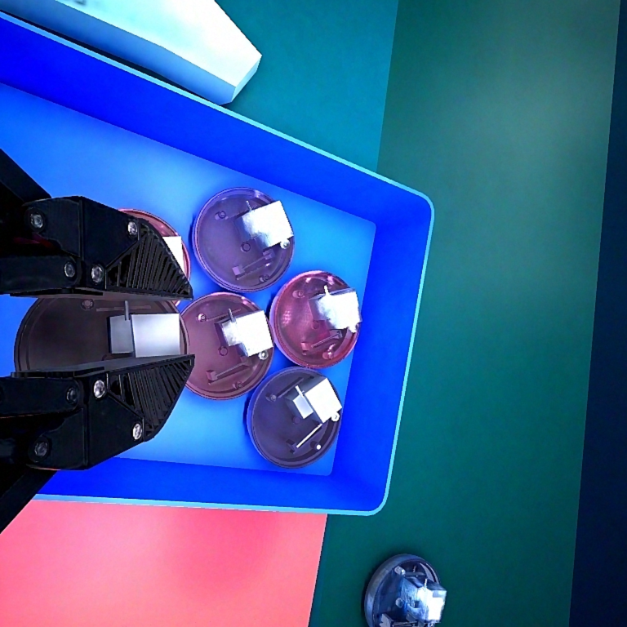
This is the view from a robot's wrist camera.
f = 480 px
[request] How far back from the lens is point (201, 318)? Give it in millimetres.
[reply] I'd estimate 283 mm.
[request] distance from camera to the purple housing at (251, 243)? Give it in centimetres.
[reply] Close to 30.7 cm.
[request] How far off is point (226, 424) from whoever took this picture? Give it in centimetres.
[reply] Roughly 30.4 cm.
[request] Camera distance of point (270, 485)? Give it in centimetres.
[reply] Roughly 29.0 cm from the viewpoint.
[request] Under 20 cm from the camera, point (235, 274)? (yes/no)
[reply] no
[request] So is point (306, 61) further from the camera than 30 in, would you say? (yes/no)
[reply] no
